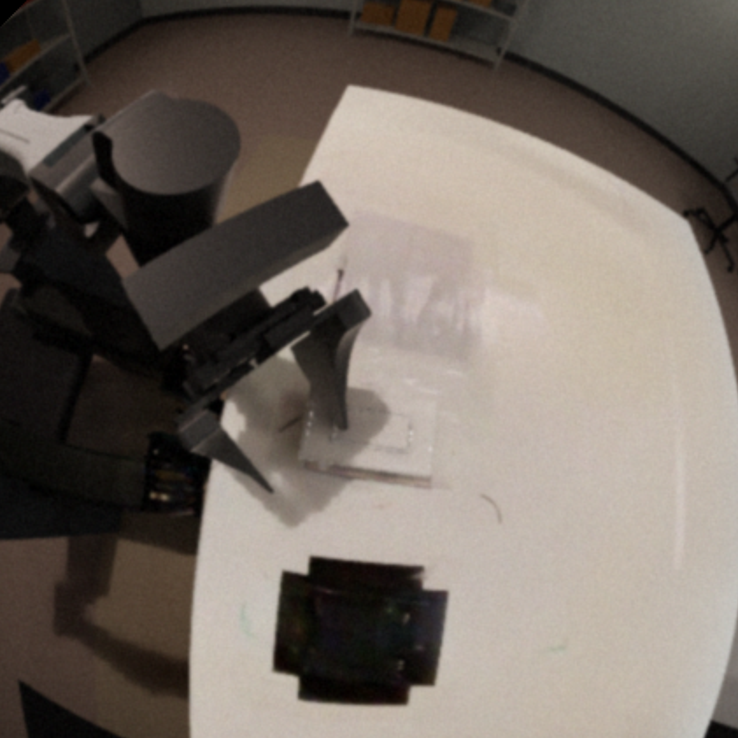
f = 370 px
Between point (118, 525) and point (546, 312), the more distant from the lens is point (118, 525).
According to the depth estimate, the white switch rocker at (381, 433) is 29.7 centimeters from the camera.
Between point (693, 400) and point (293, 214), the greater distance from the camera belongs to point (693, 400).
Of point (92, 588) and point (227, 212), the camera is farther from point (227, 212).
